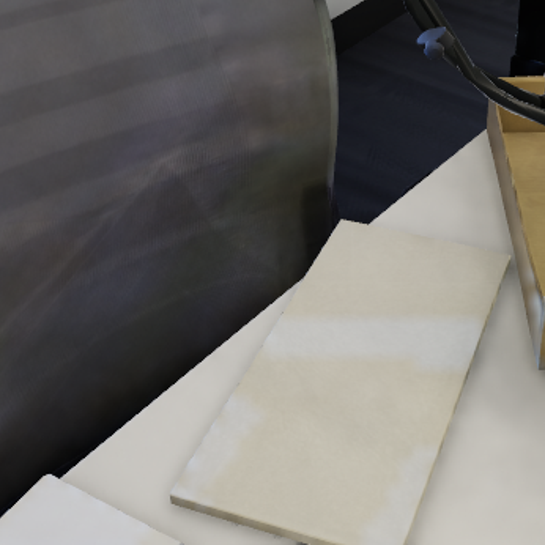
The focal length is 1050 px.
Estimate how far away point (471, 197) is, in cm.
73.8
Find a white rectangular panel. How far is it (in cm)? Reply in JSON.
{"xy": [318, 383], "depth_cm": 57.5}
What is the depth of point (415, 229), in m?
0.707
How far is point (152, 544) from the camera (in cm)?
49.2
